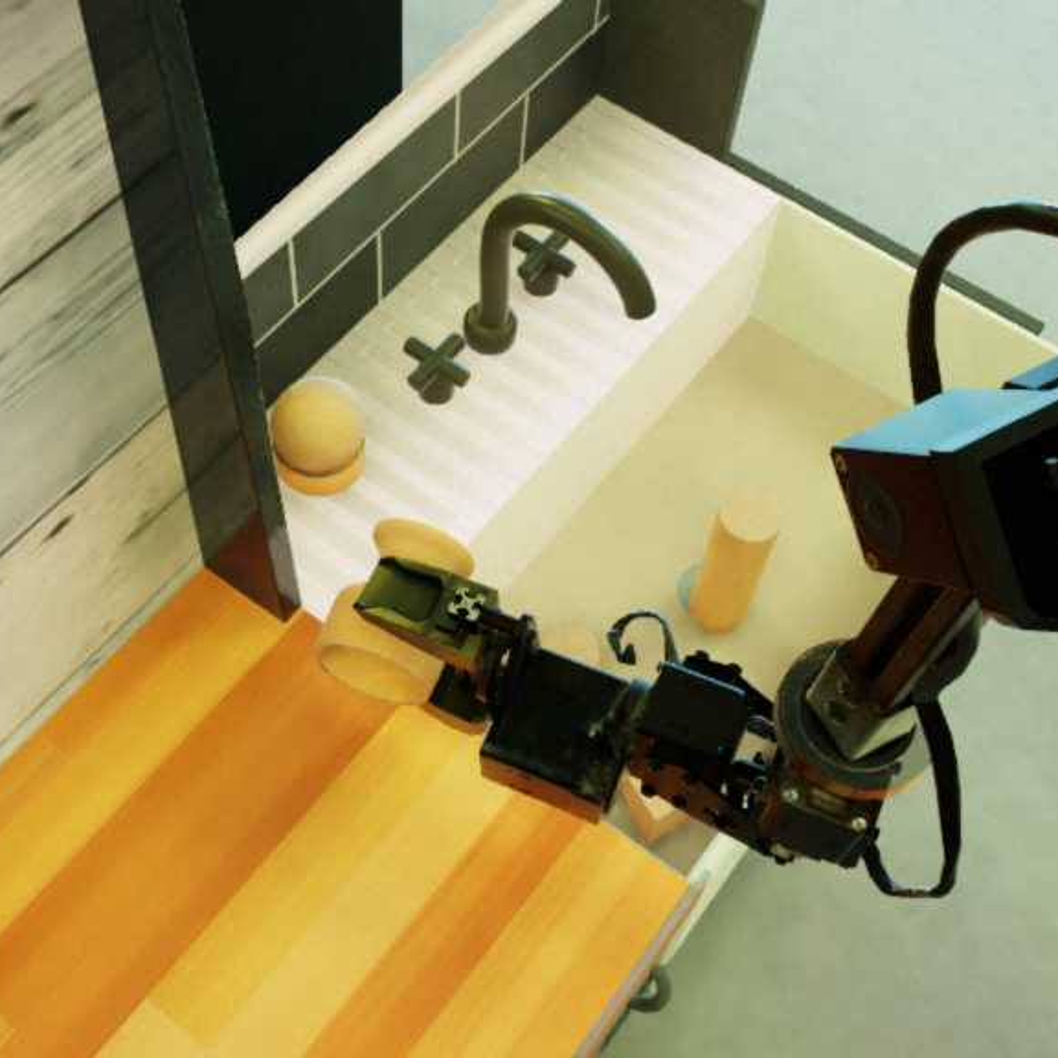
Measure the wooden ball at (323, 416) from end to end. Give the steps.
Physical size ≈ 4.1 cm
Edges: (283, 457), (351, 389)
Apparent size = √((351 - 283)² + (457 - 389)²) = 96 px
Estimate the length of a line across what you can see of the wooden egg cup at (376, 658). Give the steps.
Physical size ≈ 4.9 cm
Edges: (330, 610), (420, 704)
Apparent size = √((420 - 330)² + (704 - 610)²) = 130 px
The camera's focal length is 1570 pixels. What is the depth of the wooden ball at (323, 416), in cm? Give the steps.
Depth = focal length × physical size / apparent size = 1570 × 4.1 / 96 = 67.1 cm
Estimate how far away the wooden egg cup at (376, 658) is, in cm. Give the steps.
Depth = focal length × physical size / apparent size = 1570 × 4.9 / 130 = 59.2 cm
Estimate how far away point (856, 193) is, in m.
1.56
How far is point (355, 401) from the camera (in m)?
0.68
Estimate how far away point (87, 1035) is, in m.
0.58
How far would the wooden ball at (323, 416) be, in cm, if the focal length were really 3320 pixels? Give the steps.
Depth = focal length × physical size / apparent size = 3320 × 4.1 / 96 = 141.8 cm
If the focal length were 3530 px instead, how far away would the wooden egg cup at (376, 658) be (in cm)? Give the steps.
Depth = focal length × physical size / apparent size = 3530 × 4.9 / 130 = 133.1 cm
